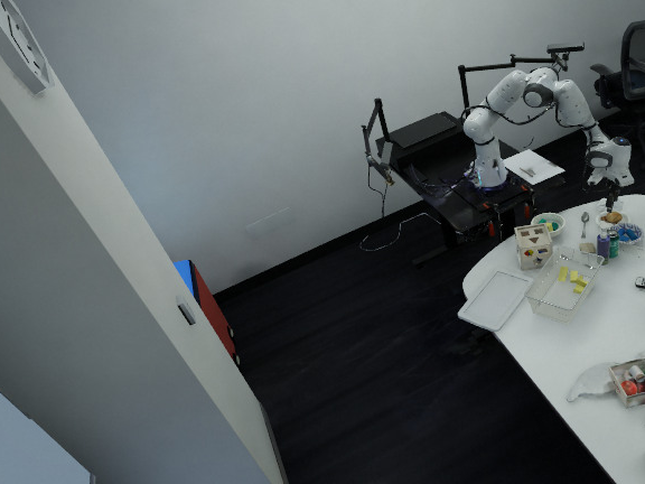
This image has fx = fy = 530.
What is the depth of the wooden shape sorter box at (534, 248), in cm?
241.6
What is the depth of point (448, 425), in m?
2.698
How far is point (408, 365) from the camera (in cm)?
304.6
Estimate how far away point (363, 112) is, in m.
3.582
